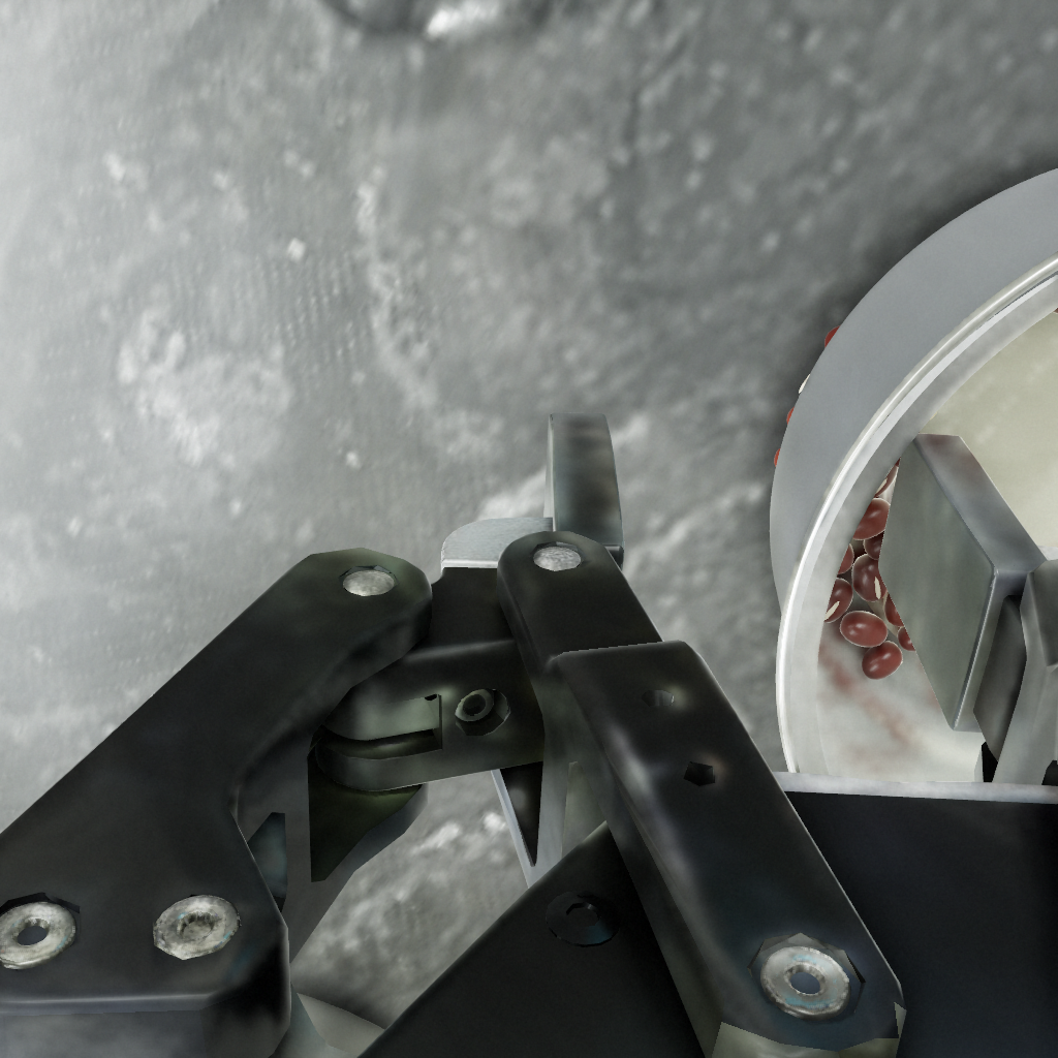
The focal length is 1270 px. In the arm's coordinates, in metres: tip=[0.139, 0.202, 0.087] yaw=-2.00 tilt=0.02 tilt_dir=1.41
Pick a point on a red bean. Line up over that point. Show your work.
Red bean: at (859, 629)
Spot straight below the gripper: (715, 382)
Gap right in the picture ≈ 0.029 m
Gap up in the picture ≈ -0.041 m
Picture right, in the arm's axes = (cos(yaw), sin(yaw)) = (cos(-2.00), sin(-2.00)) = (-0.416, -0.909)
Picture up, in the arm's axes = (-sin(yaw), cos(yaw)) = (0.909, -0.416)
Move = gap right · picture right + gap up · picture up = 0.029 · (-0.416, -0.909) + (-0.041) · (0.909, -0.416) = (-0.049, -0.009) m
Target = tip + move = (0.139, 0.202) + (-0.049, -0.009) = (0.090, 0.193) m
Distance to move = √((-0.049)² + (-0.009)²) = 0.050 m
Lined up before the move (within 0.02 m)? 0.050 ≥ 0.02, so no
